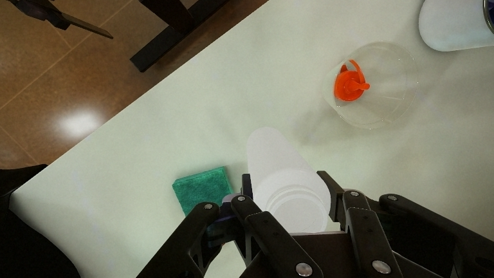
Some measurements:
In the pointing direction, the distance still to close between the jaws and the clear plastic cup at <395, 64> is eighty-seven millimetres.
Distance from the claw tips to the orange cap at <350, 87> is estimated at one hundred eighty-two millimetres.
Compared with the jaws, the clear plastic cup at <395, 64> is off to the right.
